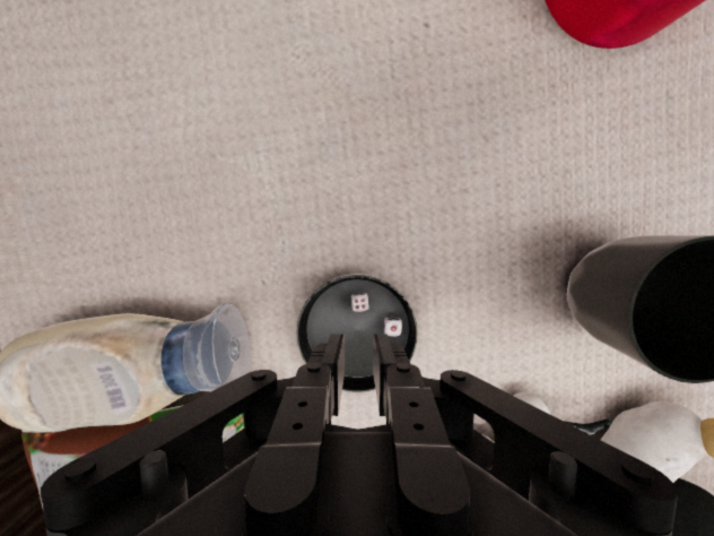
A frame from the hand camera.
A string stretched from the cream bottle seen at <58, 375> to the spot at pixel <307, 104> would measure 0.223 metres.
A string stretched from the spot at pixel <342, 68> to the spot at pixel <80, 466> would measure 0.226 metres.
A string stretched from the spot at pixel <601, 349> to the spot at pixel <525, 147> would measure 0.158 metres.
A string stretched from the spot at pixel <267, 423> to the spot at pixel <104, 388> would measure 0.139 metres.
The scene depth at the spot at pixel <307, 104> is 0.203 metres.
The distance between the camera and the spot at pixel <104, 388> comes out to 0.175 metres.
